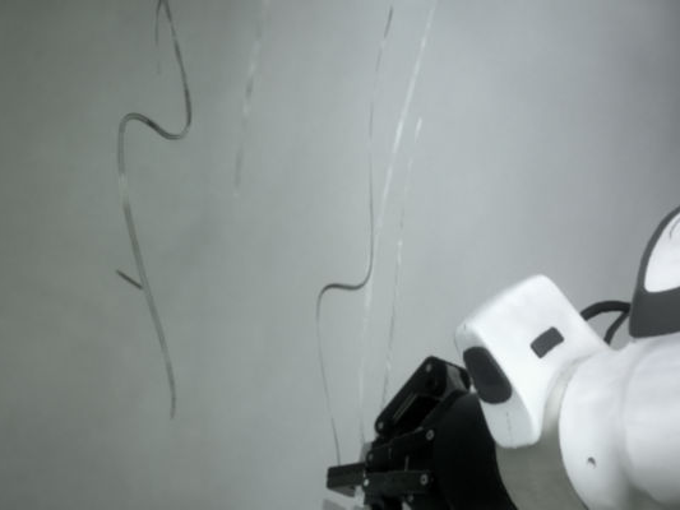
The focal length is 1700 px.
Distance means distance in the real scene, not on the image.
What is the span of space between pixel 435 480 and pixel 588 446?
0.460ft

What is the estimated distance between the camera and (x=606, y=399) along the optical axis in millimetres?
804

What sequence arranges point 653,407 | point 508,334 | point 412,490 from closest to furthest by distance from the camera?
1. point 653,407
2. point 508,334
3. point 412,490

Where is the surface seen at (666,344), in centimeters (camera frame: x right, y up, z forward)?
(15.3, -4.2, 79.5)

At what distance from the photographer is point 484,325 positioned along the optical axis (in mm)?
836

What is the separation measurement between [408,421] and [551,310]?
0.546 feet

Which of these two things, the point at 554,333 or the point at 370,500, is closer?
the point at 554,333

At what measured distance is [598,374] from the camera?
821 mm

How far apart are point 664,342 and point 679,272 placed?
3.5 centimetres

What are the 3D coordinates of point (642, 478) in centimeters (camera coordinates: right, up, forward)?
(13.9, -10.3, 78.3)

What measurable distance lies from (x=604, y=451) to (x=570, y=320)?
8.7 centimetres

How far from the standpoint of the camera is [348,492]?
1.012m

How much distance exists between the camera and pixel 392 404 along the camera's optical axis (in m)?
0.981

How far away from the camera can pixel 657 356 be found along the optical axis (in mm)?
791

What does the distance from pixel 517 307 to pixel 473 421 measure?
0.070 meters

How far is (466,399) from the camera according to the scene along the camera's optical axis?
90.6cm

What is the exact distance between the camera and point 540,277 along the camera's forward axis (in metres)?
0.870

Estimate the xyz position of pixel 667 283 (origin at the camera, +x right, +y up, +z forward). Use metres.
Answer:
(0.156, -0.014, 0.810)

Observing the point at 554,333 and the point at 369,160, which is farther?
the point at 369,160

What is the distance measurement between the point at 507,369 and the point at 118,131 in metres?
0.262

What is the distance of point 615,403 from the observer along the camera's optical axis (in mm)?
796

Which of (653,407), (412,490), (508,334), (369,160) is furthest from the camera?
(369,160)
